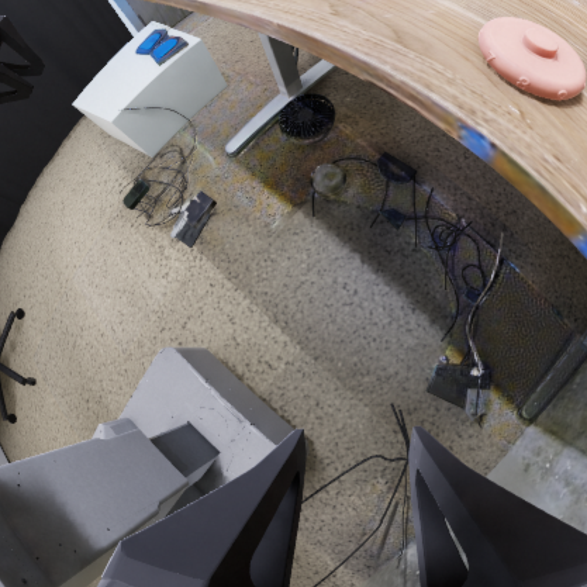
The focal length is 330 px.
the white box at (180, 72) depth value ... 107.9 cm
the red disc at (520, 48) depth value ... 14.6 cm
the point at (392, 266) depth value ... 101.4 cm
the point at (172, 216) depth value ... 123.8 cm
the point at (225, 114) depth value ... 127.0 cm
the point at (417, 314) depth value ... 97.2 cm
the point at (546, 64)-to-point at (247, 401) depth gap ... 75.1 cm
the point at (444, 332) camera distance ... 94.4 cm
